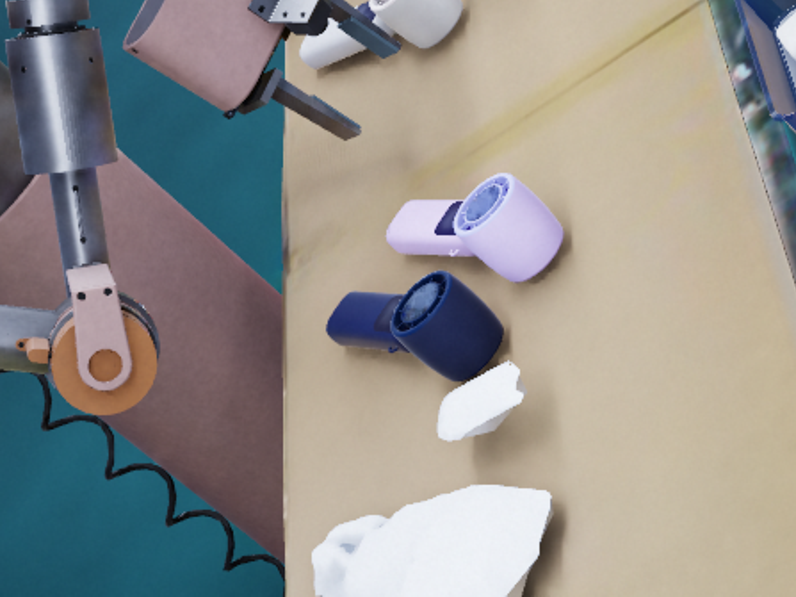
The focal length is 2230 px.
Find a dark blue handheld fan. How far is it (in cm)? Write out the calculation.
Location: (365, 319)
Opposite edges: (407, 352), (433, 272)
Size in pixels = sqrt((433 - 407)^2 + (352 - 272)^2) = 84 px
Real size: about 5.5 cm
Depth = focal length * real size / size in pixels = 2230 * 5.5 / 84 = 146.0 cm
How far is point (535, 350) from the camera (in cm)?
143.1
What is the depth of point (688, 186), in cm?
145.2
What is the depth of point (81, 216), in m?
1.45
